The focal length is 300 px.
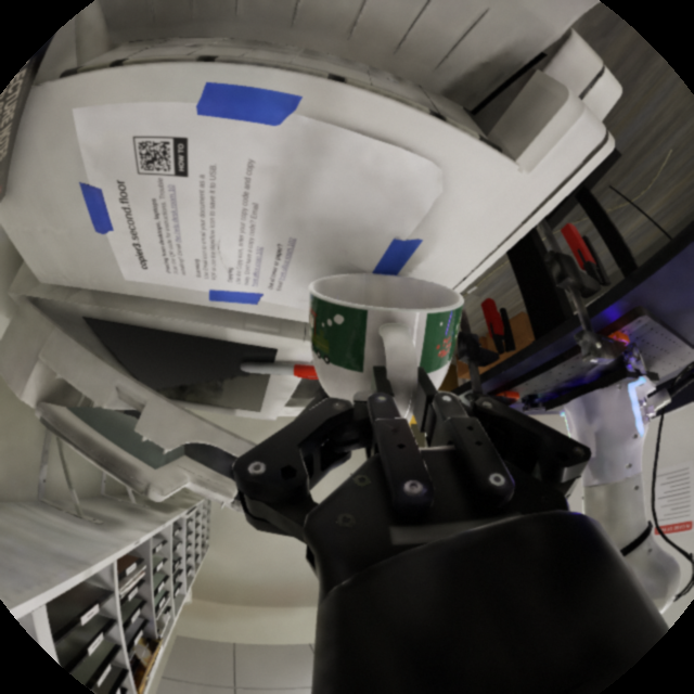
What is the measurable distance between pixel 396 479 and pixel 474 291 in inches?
81.19

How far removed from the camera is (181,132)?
135 mm

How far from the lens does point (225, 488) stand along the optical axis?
17.65 inches

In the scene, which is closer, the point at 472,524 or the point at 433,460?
the point at 472,524

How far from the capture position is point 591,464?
0.309 m

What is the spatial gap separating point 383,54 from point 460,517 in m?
0.291

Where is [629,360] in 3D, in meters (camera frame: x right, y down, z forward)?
(0.370, 0.018, 0.261)

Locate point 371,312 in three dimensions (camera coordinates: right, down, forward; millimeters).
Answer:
(14, -20, 171)

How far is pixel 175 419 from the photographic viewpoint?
0.941 feet

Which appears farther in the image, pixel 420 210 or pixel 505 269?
pixel 505 269

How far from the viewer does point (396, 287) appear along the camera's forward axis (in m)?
0.277

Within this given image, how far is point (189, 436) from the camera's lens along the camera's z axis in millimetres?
286

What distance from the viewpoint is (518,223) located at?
205mm

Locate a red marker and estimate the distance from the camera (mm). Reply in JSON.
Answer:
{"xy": [259, 368], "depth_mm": 435}

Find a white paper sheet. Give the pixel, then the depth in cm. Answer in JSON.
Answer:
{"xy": [183, 215], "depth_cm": 20.2}

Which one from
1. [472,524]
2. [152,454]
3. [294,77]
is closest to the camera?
[472,524]

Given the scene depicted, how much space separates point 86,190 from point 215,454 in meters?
0.580

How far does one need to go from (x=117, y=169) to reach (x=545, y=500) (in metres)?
0.308

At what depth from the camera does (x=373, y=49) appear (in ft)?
0.483
